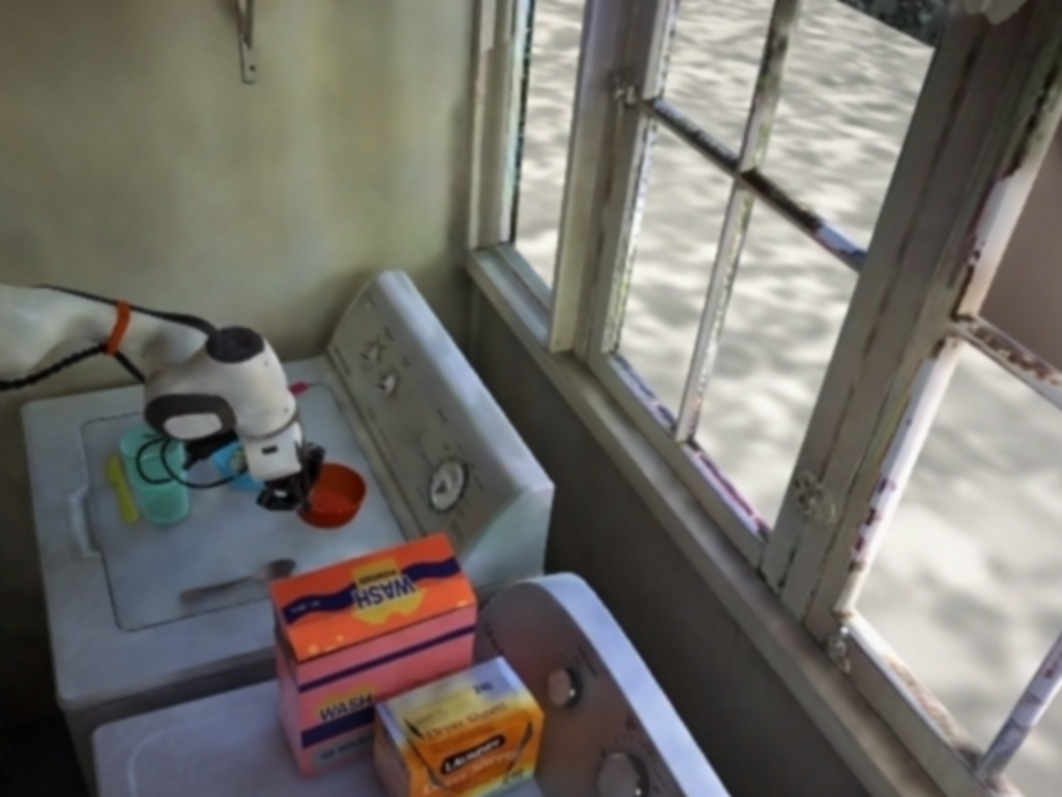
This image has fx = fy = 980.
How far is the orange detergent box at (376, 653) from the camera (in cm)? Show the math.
Physical span ≈ 24.5 cm
Endpoints: (278, 683), (474, 624)
Apparent span = √((474 - 278)² + (683 - 624)²) = 205 px
Depth = focal length · physical span / apparent span = 980 · 24.5 / 205 = 117.1 cm
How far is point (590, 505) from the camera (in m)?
1.744
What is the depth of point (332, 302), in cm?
195.0
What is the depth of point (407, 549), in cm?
120.8
